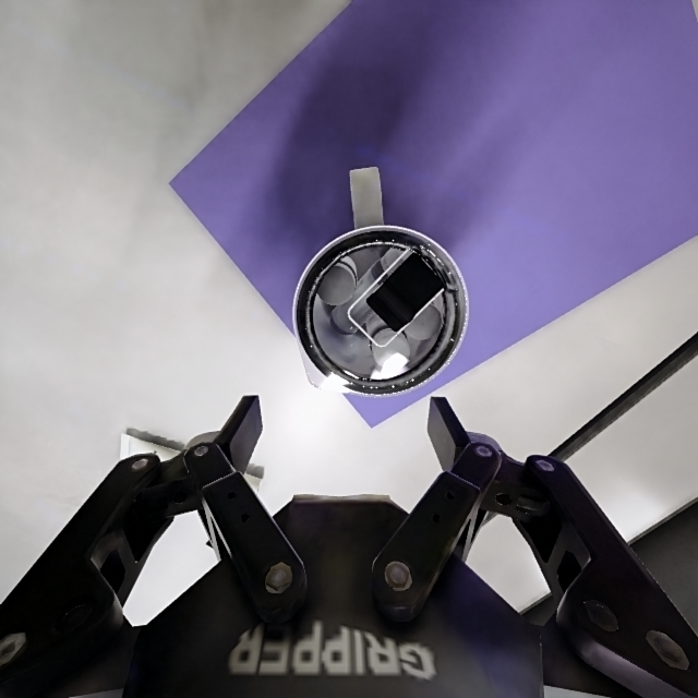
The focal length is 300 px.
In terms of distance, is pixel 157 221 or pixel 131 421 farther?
pixel 131 421

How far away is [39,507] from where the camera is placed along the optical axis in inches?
13.16

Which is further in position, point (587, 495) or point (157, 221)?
point (157, 221)

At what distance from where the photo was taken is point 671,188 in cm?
21.2

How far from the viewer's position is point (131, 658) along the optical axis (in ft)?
0.196

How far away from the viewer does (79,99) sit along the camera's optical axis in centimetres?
20.1

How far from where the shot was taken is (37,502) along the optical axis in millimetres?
331

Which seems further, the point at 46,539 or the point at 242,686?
the point at 46,539

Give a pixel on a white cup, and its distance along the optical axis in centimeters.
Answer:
[360,194], 14.1 centimeters

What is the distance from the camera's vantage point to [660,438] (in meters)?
0.290

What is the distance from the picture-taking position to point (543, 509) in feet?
0.336

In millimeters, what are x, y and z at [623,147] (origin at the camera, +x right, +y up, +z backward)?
(190, 139, -204)

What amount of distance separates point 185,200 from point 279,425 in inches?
8.14

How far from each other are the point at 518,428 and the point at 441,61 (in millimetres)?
300

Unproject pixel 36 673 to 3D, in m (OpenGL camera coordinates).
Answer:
(-0.057, -0.060, -0.054)

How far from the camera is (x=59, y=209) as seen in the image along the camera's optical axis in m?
0.225

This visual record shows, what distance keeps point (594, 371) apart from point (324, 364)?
0.261 meters

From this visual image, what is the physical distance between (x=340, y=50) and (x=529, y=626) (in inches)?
11.08

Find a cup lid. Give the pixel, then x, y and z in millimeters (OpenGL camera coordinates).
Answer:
(364, 295), at (8, 27, -150)
